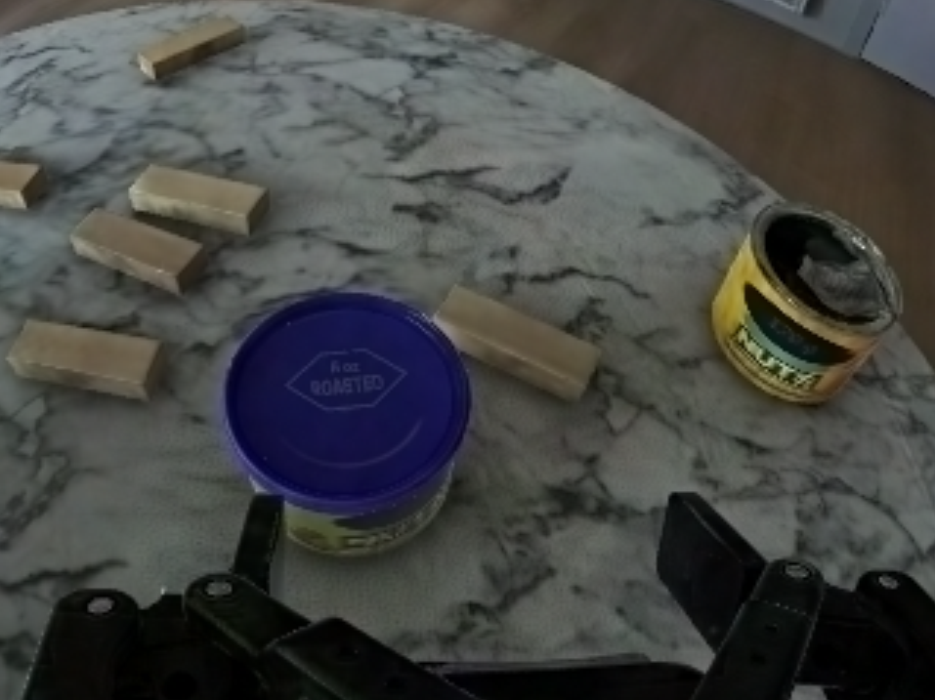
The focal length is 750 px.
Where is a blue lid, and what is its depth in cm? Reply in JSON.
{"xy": [359, 370], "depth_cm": 26.3}
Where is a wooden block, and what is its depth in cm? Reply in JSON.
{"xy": [162, 265], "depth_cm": 35.4}
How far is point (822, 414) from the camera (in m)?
0.330
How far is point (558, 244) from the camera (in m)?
0.382
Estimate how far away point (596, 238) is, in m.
0.385
